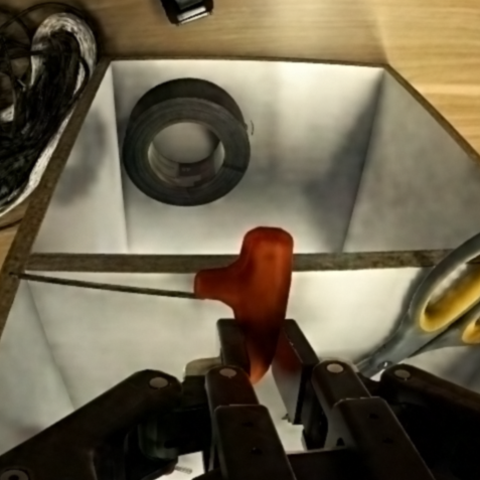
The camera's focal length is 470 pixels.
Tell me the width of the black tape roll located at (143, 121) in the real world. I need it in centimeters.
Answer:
12.3 centimeters.
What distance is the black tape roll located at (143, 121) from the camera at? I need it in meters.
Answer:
0.436 meters.
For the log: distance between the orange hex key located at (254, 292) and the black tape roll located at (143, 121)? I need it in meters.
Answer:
0.313 meters.
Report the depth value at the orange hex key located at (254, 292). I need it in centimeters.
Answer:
14.7 centimeters.
